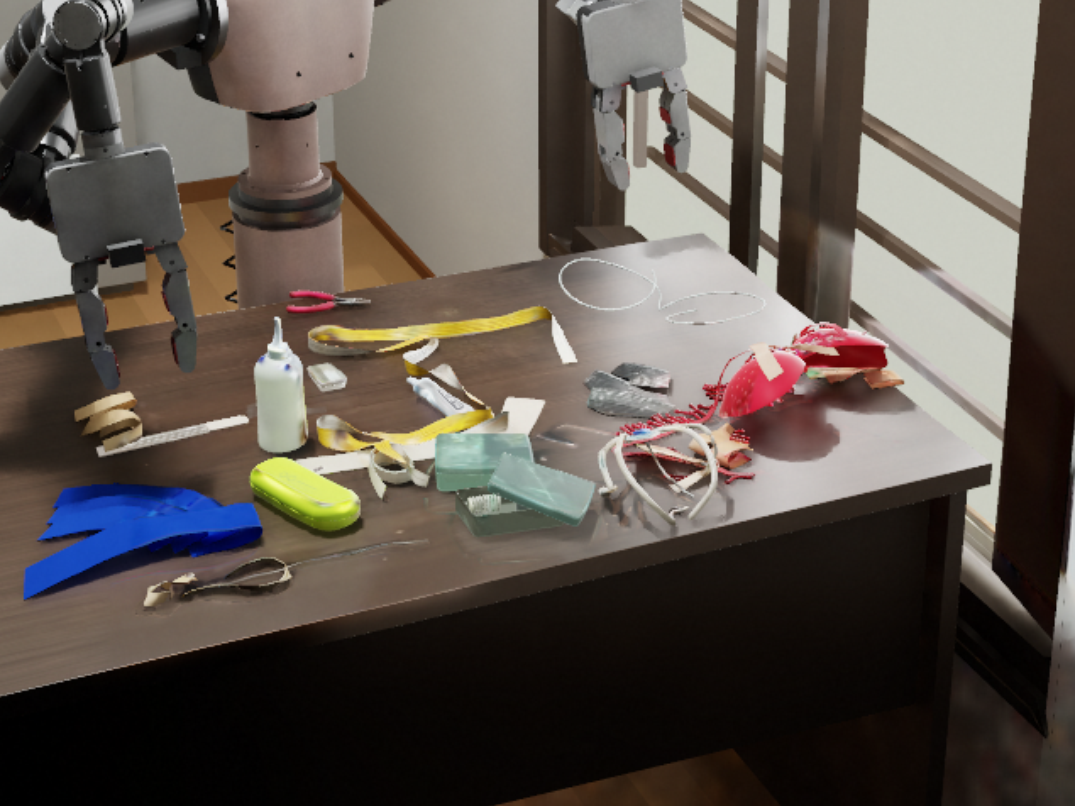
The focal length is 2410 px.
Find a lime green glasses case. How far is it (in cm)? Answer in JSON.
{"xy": [276, 480], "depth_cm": 282.6}
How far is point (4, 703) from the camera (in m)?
2.490
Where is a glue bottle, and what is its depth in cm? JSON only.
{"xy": [278, 376], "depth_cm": 291.7}
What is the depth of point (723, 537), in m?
2.791
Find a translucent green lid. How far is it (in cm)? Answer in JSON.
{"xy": [561, 495], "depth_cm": 278.5}
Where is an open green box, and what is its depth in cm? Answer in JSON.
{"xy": [503, 517], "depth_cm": 276.1}
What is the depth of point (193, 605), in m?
2.642
